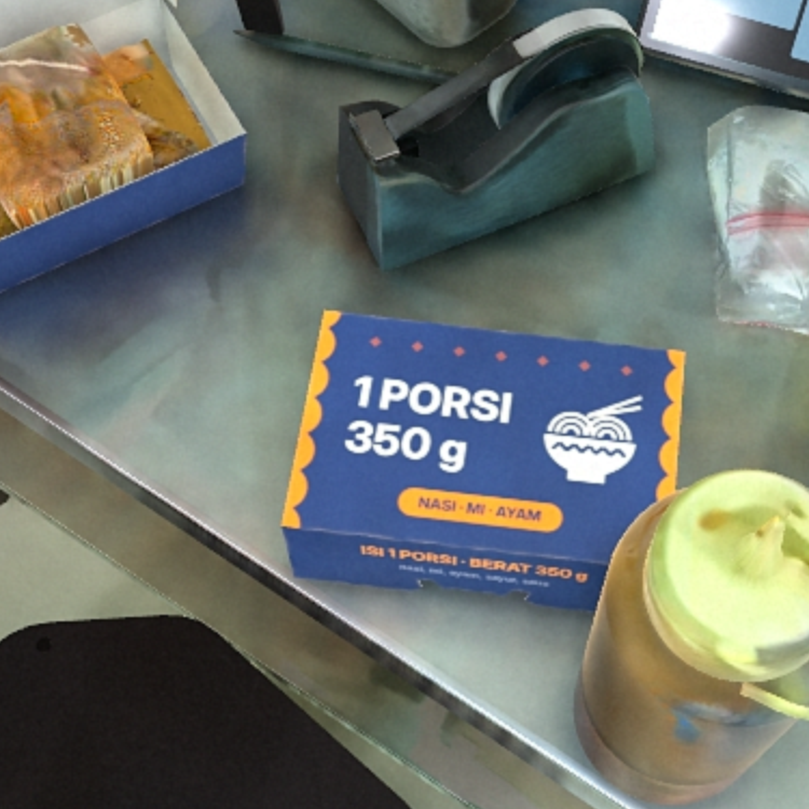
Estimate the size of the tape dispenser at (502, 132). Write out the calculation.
Actual span ≈ 16.1 cm
Edge pixels: (345, 196), (638, 79)
Apparent span = √((638 − 345)² + (196 − 79)²) = 315 px
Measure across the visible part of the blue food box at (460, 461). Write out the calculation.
Actual span ≈ 17.2 cm
Edge pixels: (298, 442), (674, 486)
Apparent span = √((674 − 298)² + (486 − 442)²) = 379 px
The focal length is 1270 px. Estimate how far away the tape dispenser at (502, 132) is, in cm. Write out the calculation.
Distance from the camera = focal length × actual span ÷ apparent span = 1270 × 16.1 ÷ 315 = 64.9 cm
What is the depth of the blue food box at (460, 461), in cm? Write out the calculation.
Distance from the camera = focal length × actual span ÷ apparent span = 1270 × 17.2 ÷ 379 = 57.6 cm
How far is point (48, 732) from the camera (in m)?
1.013
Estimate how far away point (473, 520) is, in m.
0.563
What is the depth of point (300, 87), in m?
0.711
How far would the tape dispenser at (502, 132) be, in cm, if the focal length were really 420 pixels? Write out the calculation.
Distance from the camera = focal length × actual span ÷ apparent span = 420 × 16.1 ÷ 315 = 21.5 cm
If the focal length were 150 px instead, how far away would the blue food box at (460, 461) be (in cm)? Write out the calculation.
Distance from the camera = focal length × actual span ÷ apparent span = 150 × 17.2 ÷ 379 = 6.8 cm
